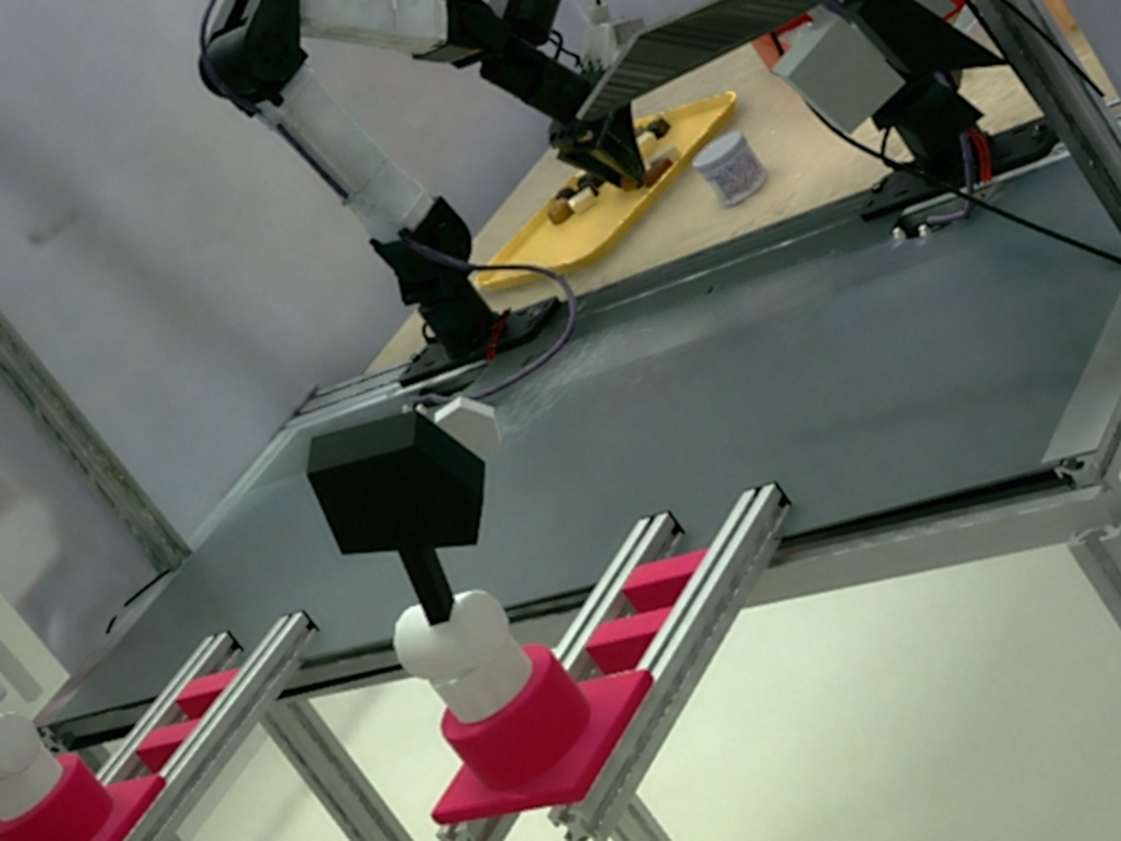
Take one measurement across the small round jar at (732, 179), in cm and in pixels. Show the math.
True size: about 5.6 cm
Edges: (714, 193), (760, 161)
Size in the image = sqrt((760 - 714)^2 + (193 - 161)^2) = 56 px
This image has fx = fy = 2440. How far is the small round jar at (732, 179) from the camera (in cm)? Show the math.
Distance from the camera = focal length * true size / size in the image = 2440 * 5.6 / 56 = 244.0 cm
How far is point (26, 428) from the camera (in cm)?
239.9
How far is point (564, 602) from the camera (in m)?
1.88
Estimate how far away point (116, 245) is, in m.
2.54
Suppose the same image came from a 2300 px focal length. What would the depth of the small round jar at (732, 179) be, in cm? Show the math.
Distance from the camera = focal length * true size / size in the image = 2300 * 5.6 / 56 = 230.0 cm
